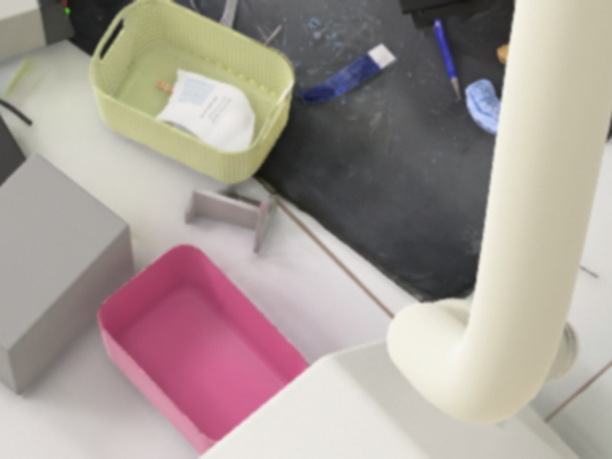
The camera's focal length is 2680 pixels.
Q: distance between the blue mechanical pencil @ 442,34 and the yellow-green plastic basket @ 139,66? Approx. 1.0 ft.
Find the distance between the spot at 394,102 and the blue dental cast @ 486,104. Approx. 0.3 ft.
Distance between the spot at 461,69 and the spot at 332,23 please Approx. 0.4 ft.
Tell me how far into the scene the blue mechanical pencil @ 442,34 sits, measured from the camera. Approx. 8.4 ft.
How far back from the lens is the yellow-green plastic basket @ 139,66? Approx. 8.3 ft.
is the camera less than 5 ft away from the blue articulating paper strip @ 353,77 No.
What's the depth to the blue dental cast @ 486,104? Approx. 8.2 ft.
